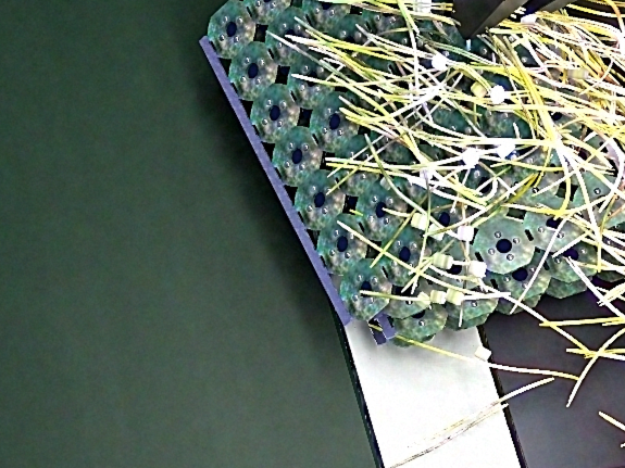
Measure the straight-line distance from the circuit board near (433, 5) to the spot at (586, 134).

Roughly 77 mm in a straight line.

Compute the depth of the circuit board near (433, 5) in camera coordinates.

The circuit board near (433, 5) sits about 1088 mm away.

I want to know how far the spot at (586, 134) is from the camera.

The camera is 1127 mm from the spot at (586, 134).

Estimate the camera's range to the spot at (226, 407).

1116 mm.

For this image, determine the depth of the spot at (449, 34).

1082 mm.

